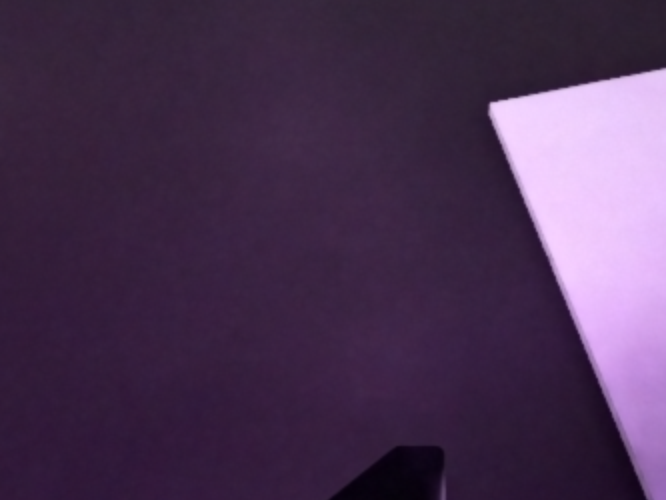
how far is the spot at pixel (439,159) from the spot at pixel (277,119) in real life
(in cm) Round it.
7 centimetres.
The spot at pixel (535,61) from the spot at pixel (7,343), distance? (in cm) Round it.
25 centimetres.
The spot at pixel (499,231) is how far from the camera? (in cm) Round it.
33 centimetres.
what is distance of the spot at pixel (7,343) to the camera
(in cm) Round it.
32 centimetres.
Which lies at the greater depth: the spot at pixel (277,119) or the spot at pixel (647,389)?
The spot at pixel (277,119).
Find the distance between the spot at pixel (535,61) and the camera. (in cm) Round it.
38 centimetres.
